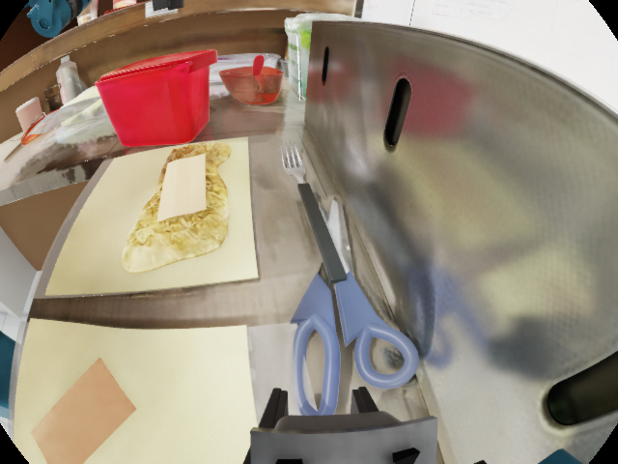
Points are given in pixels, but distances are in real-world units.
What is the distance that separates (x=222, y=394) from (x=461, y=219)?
0.155m

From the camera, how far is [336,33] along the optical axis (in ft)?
0.643

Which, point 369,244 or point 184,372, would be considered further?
point 369,244

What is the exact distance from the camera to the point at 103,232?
0.621 ft

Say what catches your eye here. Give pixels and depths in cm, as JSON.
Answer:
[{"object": "yellow filled dough sheet", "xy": [89, 256], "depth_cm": 16.8}, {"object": "blue handled scissors", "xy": [363, 326], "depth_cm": 15.1}, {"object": "orange-brown rectangular slice", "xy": [92, 400], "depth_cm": 9.0}, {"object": "yellow-brown shredded filling", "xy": [158, 251], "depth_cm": 17.5}, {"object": "red box", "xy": [152, 101], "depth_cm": 24.7}]

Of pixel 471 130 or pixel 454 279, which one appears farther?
pixel 454 279

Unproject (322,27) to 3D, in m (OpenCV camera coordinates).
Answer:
(0.016, -0.246, 0.231)

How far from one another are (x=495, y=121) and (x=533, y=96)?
0.065ft

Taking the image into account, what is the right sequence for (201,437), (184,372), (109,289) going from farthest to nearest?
(109,289) → (184,372) → (201,437)

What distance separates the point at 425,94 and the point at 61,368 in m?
0.294

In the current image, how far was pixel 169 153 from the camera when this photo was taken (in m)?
0.292

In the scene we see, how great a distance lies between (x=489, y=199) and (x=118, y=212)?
11.82 inches

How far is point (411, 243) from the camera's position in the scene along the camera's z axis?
0.139 meters

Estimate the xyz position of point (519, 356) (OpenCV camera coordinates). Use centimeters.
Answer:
(7.9, 4.7, 6.2)

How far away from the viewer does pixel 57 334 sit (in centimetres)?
11.3

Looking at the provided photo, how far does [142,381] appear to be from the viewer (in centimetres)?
11.2

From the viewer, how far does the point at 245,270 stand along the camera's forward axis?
0.182 metres

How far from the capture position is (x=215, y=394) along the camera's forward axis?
4.61 inches
